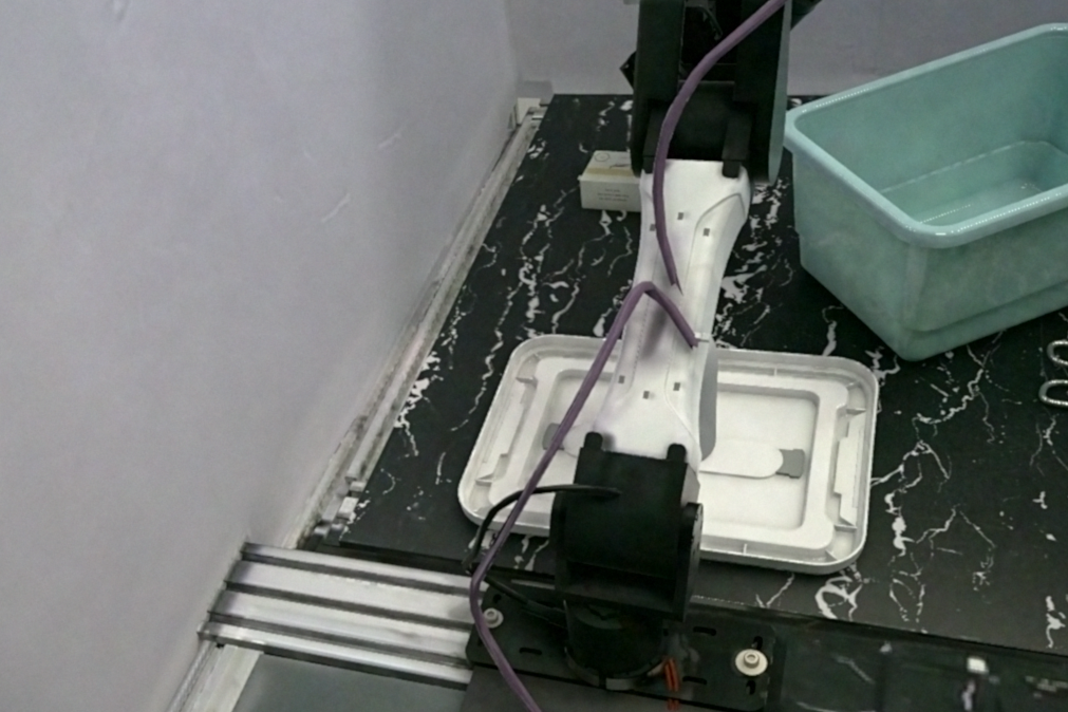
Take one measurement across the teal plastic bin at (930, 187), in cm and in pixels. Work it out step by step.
True size ≈ 23.6 cm
Edge pixels: (927, 63), (1014, 325)
Size in pixels = √((1014 - 927)² + (325 - 63)²) = 276 px
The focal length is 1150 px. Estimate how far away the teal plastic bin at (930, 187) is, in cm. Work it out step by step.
Distance from the camera = focal length · true size / size in pixels = 1150 · 23.6 / 276 = 98.3 cm
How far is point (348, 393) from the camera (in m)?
1.054
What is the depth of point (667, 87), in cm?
72.5
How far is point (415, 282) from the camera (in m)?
1.161
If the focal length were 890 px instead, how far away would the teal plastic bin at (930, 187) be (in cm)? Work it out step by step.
Distance from the camera = focal length · true size / size in pixels = 890 · 23.6 / 276 = 76.1 cm
